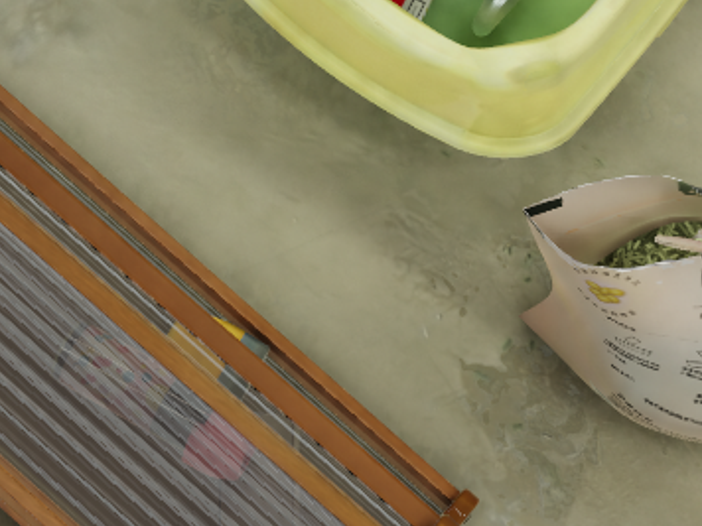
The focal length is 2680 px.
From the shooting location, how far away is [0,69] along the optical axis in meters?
1.641

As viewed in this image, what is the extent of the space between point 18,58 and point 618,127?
371 mm

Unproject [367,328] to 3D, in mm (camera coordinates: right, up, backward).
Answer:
(10, -39, -1624)

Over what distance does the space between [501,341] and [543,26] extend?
20.1 cm

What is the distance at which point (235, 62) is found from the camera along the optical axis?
1.653 meters

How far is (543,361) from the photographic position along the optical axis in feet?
5.339

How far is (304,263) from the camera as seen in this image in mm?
1630

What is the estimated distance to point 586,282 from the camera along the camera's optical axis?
1460 millimetres

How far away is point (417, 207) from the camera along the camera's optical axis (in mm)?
1642

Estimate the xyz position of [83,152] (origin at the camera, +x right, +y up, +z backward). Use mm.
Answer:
(-162, 67, -1634)

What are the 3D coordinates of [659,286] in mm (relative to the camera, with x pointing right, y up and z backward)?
(168, -13, -1453)

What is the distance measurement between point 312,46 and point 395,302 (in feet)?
0.560

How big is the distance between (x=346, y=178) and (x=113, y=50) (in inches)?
6.40

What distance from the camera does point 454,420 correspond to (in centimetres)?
161.6

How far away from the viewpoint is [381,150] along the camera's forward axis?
164.8 cm

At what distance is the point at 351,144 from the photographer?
164.7 centimetres
